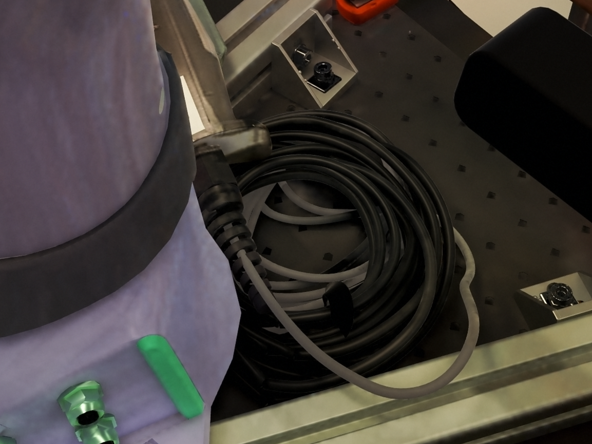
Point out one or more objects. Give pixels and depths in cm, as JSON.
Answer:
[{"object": "grey cable", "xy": [300, 299], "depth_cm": 49.8}, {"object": "coiled black cable", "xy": [424, 296], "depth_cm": 47.5}]

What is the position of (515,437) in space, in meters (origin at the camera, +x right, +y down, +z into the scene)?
(0.106, 0.104, 0.456)

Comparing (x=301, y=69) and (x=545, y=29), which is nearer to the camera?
(x=545, y=29)

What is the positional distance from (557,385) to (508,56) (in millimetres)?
221

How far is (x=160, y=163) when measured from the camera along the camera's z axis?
0.321m

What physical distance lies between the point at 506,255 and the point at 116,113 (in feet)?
1.002

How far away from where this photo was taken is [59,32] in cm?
23.5

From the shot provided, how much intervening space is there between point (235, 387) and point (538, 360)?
6.00 inches

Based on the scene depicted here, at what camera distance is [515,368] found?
1.501 feet

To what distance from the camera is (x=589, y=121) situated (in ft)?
0.841

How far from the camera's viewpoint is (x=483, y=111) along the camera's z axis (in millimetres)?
282

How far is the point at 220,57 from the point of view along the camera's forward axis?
0.534 metres

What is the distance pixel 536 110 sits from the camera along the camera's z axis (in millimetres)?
266

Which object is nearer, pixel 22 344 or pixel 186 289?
pixel 22 344

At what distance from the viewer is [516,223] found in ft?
1.779

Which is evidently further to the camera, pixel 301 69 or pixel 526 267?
pixel 301 69

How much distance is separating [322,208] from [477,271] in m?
0.095

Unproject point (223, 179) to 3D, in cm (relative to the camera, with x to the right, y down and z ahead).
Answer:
(-3.7, -2.2, 48.3)
